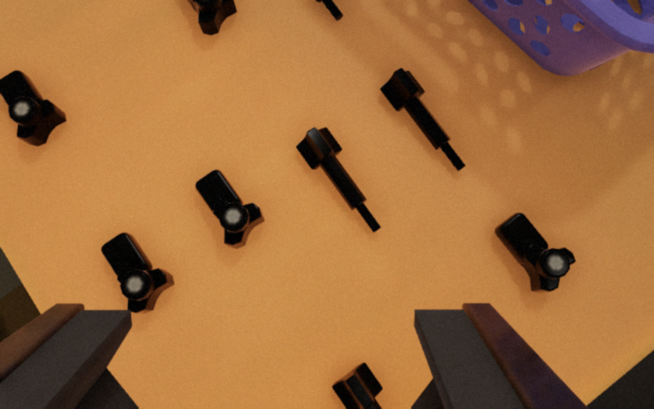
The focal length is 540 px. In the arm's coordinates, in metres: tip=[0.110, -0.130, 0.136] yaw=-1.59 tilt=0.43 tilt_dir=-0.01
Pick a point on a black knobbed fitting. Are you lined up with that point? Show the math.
Black knobbed fitting: pixel (540, 273)
Where the gripper would land: (305, 338)
Offset right in the image: about 0.086 m
Offset up in the image: about 0.024 m
Image right, in the arm's axes = (cos(yaw), sin(yaw)) = (cos(-1.59), sin(-1.59)) = (-0.019, -1.000)
Image up, in the arm's axes = (-sin(yaw), cos(yaw)) = (1.000, -0.019)
Move = offset right * image right + offset up * image up = 0.086 * (-0.019, -1.000) + 0.024 * (1.000, -0.019) = (0.022, -0.086) m
New position = tip + move = (0.110, -0.130) + (0.022, -0.086) = (0.132, -0.216) m
Length of the move = sqrt(0.022^2 + (-0.086)^2) = 0.089 m
Lined up (within 0.02 m)? 0.089 >= 0.02, so no
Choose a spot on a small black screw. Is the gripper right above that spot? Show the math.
Small black screw: pixel (312, 150)
Where the gripper would land: (305, 338)
Offset right in the image: about 0.002 m
Offset up in the image: about 0.072 m
Image right, in the arm's axes = (cos(yaw), sin(yaw)) = (cos(-1.59), sin(-1.59)) = (-0.019, -1.000)
Image up, in the arm's axes = (-sin(yaw), cos(yaw)) = (1.000, -0.019)
Move = offset right * image right + offset up * image up = 0.002 * (-0.019, -1.000) + 0.072 * (1.000, -0.019) = (0.072, -0.003) m
New position = tip + move = (0.110, -0.130) + (0.072, -0.003) = (0.182, -0.133) m
Length of the move = sqrt(0.072^2 + (-0.003)^2) = 0.072 m
Lined up (within 0.02 m)? 0.072 >= 0.02, so no
